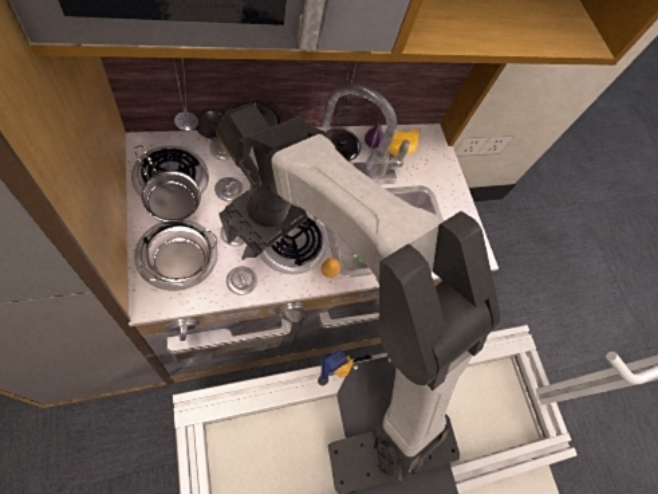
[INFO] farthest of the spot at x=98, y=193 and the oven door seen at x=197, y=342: the oven door seen at x=197, y=342
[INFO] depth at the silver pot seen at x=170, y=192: 82.9cm
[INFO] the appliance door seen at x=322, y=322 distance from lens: 92.5cm
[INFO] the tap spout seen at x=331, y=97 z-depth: 80.8cm
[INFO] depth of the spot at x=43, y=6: 39.1cm
